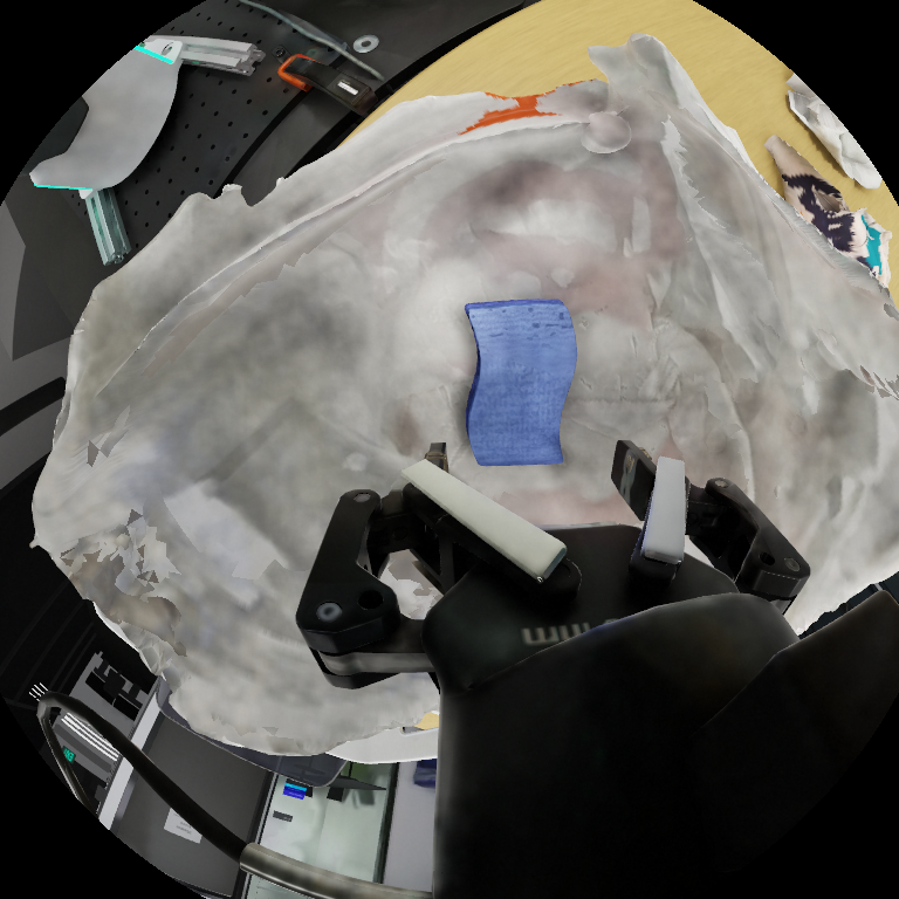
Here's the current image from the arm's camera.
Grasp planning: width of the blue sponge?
approx. 65 millimeters
